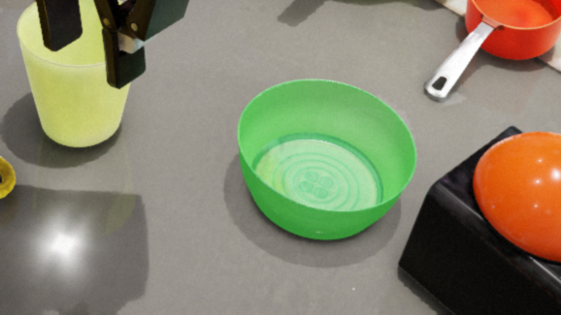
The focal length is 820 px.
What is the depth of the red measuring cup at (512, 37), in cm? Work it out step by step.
True size ≈ 7.6 cm
Edge pixels: (465, 16), (546, 52)
Size in the image = sqrt((546 - 465)^2 + (52 - 16)^2) = 89 px
Depth = focal length * true size / size in the image = 820 * 7.6 / 89 = 70.0 cm
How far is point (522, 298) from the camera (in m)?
0.460
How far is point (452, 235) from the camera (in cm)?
48.1
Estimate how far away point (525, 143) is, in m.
0.472
